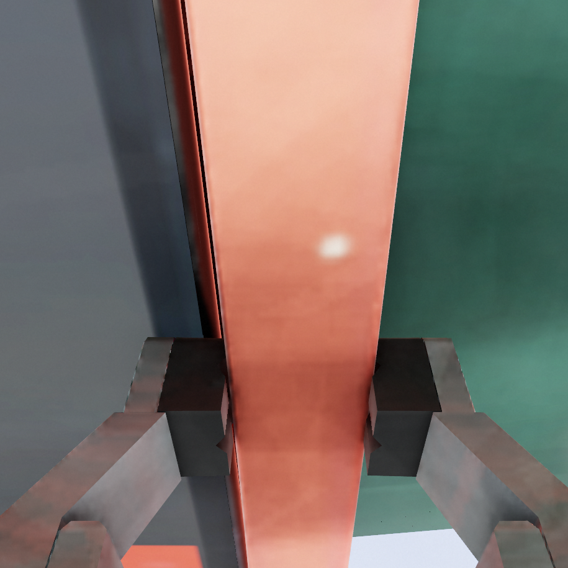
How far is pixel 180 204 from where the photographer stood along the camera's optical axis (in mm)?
80

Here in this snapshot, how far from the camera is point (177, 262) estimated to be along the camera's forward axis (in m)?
0.087

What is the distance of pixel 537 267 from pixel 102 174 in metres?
0.102

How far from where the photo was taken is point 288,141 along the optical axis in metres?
0.062

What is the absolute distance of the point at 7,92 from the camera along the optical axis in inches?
2.76

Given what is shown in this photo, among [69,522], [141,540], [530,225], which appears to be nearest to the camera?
[69,522]

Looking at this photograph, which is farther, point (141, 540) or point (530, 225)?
point (141, 540)

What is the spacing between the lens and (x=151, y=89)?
0.069m

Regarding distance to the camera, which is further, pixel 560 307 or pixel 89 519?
pixel 560 307

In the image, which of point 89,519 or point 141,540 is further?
point 141,540

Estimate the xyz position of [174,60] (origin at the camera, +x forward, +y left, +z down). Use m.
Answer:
(0.067, 0.013, -0.027)

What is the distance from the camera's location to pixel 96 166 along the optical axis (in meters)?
0.077

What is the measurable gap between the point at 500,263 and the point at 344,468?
63 mm

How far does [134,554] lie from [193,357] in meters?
0.094

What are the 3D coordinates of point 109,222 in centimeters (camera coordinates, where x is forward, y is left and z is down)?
(8.3, 2.6, -0.9)

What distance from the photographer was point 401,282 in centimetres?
13.4

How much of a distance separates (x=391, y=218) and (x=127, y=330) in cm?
5.3

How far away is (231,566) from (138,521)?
0.086 metres

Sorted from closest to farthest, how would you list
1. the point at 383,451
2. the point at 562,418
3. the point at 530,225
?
1. the point at 383,451
2. the point at 530,225
3. the point at 562,418

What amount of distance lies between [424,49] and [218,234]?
5.7 centimetres

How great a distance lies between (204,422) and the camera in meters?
0.083

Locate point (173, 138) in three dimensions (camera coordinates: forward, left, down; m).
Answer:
(0.073, 0.015, -0.019)

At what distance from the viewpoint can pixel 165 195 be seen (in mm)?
79
